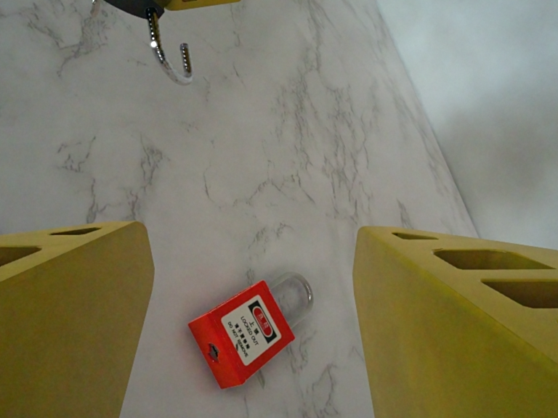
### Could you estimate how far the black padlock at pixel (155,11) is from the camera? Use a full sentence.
Seen from the camera, the black padlock at pixel (155,11) lies at a depth of 17.3 centimeters.

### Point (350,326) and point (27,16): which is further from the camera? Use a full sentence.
Seen from the camera, of point (350,326) and point (27,16) the further one is point (350,326).

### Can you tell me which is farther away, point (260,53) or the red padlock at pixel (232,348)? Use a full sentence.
As for point (260,53) and the red padlock at pixel (232,348), the farther away is point (260,53).

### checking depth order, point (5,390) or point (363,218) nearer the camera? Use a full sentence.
In the depth comparison of point (5,390) and point (363,218), the closer one is point (5,390).

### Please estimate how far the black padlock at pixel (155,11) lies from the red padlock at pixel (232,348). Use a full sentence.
The red padlock at pixel (232,348) lies at a distance from the black padlock at pixel (155,11) of about 16.2 centimeters.

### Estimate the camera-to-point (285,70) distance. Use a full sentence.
Point (285,70) is at a depth of 38.7 centimeters.

